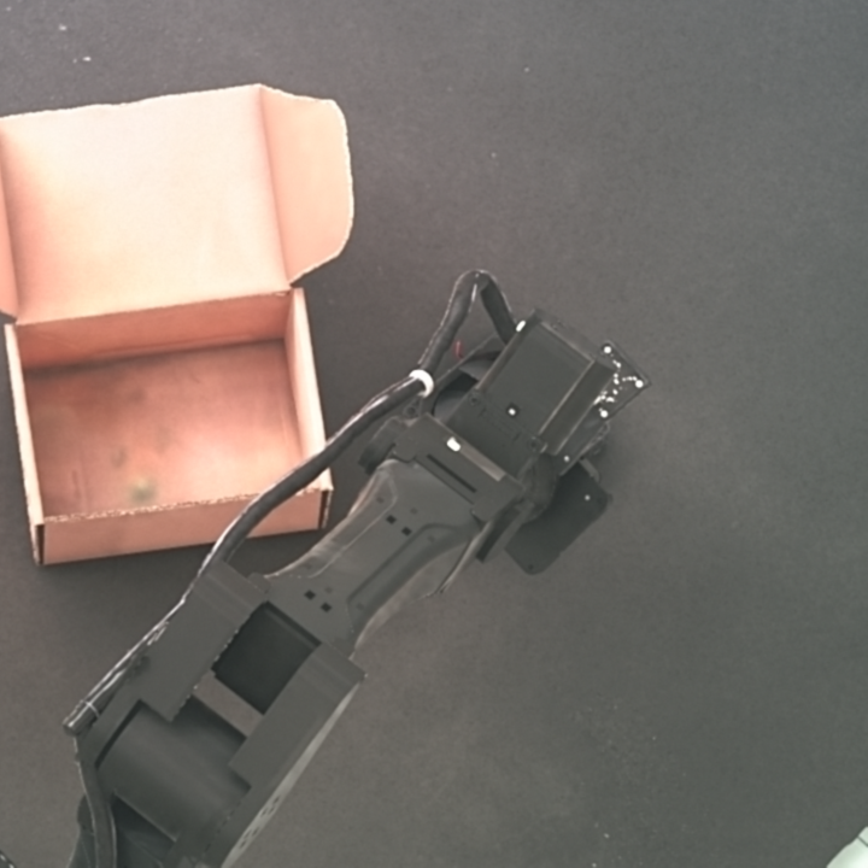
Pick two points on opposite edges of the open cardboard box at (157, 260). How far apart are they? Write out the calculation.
True size ≈ 26.2 cm
Endpoints: (137, 102), (193, 544)
Size in the image = √((193 - 137)² + (544 - 102)²) = 446 px
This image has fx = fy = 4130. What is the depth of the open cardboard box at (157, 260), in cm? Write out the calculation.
Depth = focal length × true size / size in the image = 4130 × 26.2 / 446 = 242.6 cm
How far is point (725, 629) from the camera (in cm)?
245.7
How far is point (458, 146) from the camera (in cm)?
254.6
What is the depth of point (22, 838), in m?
2.40
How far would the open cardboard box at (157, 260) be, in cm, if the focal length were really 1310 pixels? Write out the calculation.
Depth = focal length × true size / size in the image = 1310 × 26.2 / 446 = 77.0 cm
